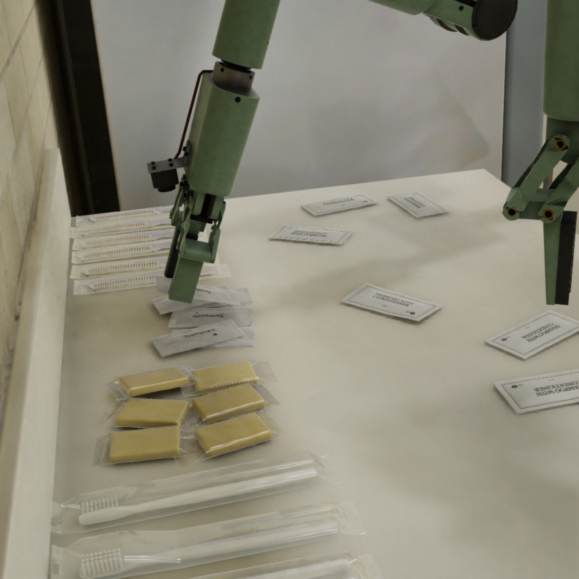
(1) Looking at this photo, is the plastic packet at (x=149, y=409) farther from the camera than point (x=18, y=402)?
Solution: yes
(2) Please tell me the depth of the white shampoo packet at (x=346, y=202) as seen from the camera.
Solution: 1.208 meters
(3) Order point (x=52, y=60) and point (x=154, y=187) by distance to the camera: which is closest?
Solution: point (x=154, y=187)
(4) closer one? the white toothpaste packet at (x=220, y=297) / the clear toothbrush packet at (x=288, y=526)
Solution: the clear toothbrush packet
(5) Where along the depth axis is point (x=554, y=396), counting from the camera?
Solution: 0.741 meters
